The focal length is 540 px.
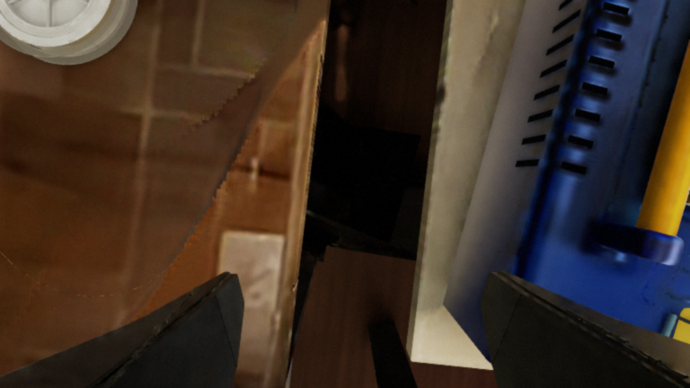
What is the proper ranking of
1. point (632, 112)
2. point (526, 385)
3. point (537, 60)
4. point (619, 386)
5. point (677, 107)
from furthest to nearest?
1. point (537, 60)
2. point (632, 112)
3. point (677, 107)
4. point (526, 385)
5. point (619, 386)

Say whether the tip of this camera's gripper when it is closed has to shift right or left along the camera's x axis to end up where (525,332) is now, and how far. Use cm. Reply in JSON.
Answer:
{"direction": "right", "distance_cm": 2.7}

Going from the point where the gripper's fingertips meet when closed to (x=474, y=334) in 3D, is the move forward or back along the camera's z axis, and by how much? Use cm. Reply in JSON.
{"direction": "forward", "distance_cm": 8.3}

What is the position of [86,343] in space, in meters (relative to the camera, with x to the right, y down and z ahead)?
(-0.031, 0.018, 0.064)

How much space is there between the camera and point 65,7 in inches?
7.12

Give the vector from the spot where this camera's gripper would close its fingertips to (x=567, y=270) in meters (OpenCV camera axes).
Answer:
(0.065, 0.009, 0.059)

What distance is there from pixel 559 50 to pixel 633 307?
0.09 m

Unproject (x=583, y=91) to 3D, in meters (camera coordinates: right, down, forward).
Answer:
(0.073, -0.032, 0.166)

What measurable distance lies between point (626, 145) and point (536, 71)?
1.92 inches

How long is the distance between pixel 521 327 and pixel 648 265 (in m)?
0.10

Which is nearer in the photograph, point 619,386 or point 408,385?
point 619,386

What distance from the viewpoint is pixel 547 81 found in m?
0.19

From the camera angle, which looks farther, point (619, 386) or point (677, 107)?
point (677, 107)

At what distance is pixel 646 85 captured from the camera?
166 millimetres

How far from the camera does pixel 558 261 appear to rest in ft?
0.55

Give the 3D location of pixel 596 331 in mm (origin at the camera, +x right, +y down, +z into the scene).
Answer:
(32, 18, 69)

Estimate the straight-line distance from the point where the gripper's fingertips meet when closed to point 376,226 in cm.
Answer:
60.1

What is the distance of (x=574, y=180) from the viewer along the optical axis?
0.547 ft

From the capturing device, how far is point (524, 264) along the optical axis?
0.17 meters

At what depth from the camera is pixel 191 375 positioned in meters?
0.08

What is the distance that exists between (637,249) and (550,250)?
27mm

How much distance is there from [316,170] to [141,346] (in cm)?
64.4

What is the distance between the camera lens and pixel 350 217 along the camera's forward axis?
0.71m

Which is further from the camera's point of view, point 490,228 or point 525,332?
point 490,228

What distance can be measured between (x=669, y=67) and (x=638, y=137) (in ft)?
0.08

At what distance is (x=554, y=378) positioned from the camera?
3.12 inches

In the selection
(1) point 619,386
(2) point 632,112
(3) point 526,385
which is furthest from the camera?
(2) point 632,112
